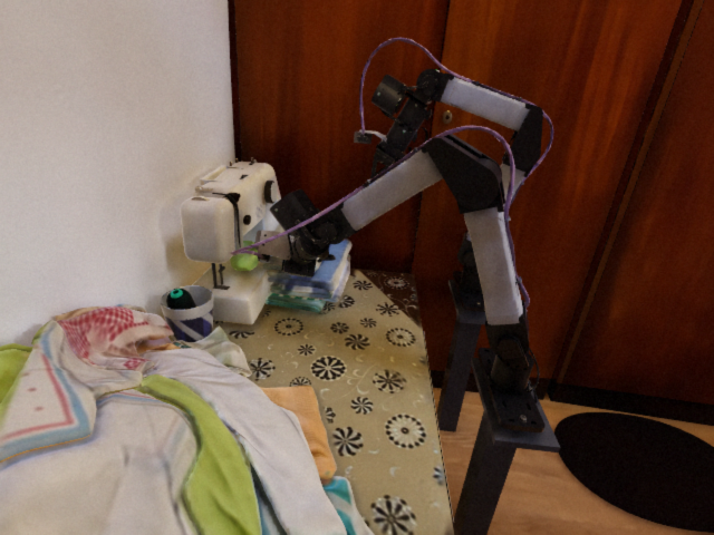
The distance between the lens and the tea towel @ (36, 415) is 32 centimetres.
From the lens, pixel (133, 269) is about 70 centimetres away.
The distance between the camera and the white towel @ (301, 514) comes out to 40 centimetres.
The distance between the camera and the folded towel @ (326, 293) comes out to 91 centimetres.
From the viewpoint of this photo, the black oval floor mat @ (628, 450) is 118 centimetres away.
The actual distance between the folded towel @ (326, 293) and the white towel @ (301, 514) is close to 55 centimetres.
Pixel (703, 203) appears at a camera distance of 103 centimetres.
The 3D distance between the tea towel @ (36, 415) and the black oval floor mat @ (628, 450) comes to 146 centimetres.
